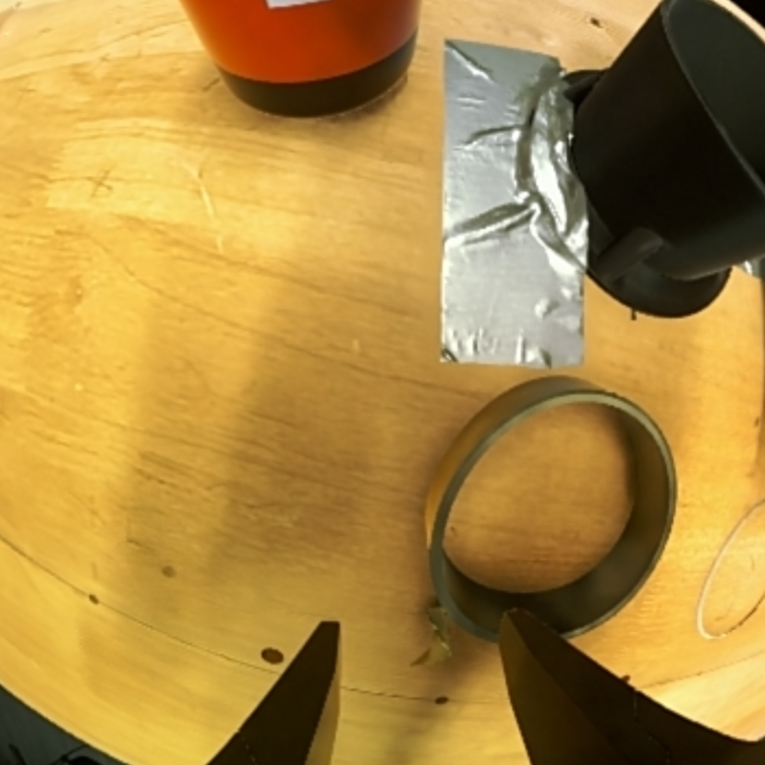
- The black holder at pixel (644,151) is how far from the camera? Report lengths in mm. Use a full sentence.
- The black holder at pixel (644,151) appears at a camera distance of 76 millimetres.
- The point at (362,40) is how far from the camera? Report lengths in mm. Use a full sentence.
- The point at (362,40) appears at a camera distance of 81 millimetres.
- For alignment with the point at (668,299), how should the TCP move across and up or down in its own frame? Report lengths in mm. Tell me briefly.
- Go 96 millimetres to the right and 72 millimetres up.
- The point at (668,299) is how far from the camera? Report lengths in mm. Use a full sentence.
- The point at (668,299) appears at a camera distance of 113 millimetres.
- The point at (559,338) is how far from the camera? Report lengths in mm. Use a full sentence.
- The point at (559,338) appears at a camera distance of 117 millimetres.
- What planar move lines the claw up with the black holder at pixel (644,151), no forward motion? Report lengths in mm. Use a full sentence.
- For the TCP to aim directly at the black holder at pixel (644,151), the required in-plane correction is 59 millimetres to the right and 110 millimetres up.
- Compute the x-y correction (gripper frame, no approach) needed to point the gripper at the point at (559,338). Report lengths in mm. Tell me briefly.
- It's 50 millimetres to the right and 57 millimetres up.
